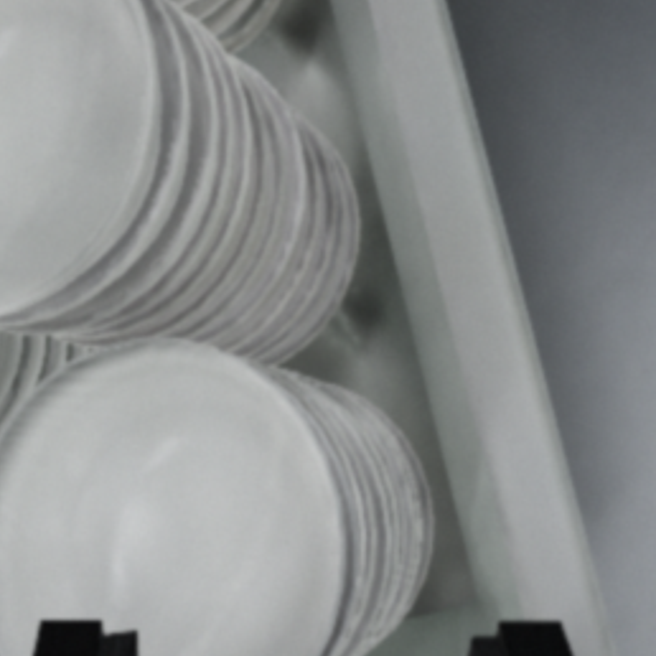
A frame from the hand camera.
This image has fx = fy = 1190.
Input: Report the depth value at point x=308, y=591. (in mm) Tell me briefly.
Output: That's 212 millimetres.
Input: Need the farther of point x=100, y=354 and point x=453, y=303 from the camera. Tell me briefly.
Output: Point x=453, y=303 is deeper.
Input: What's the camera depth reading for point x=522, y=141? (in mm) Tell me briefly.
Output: Around 350 millimetres.
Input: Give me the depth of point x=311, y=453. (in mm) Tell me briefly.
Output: Roughly 196 millimetres from the viewpoint.
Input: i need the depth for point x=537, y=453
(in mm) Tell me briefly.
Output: Somewhere near 236 millimetres.
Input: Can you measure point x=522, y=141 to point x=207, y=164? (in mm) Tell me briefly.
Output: I'd say 151 millimetres.
